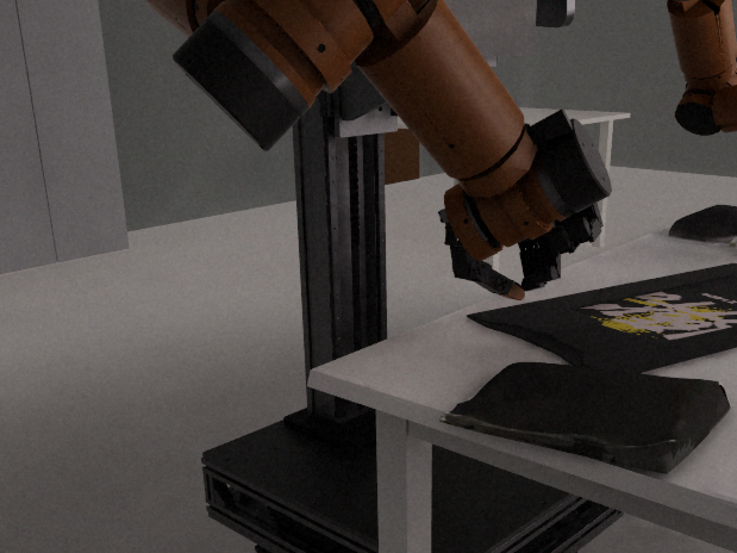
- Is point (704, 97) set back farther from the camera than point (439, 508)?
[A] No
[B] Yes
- B
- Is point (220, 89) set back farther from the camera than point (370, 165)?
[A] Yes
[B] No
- B
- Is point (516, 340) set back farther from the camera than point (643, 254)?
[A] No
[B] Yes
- A
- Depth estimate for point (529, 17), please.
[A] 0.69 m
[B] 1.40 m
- B
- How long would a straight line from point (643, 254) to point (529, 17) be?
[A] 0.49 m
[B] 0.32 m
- A
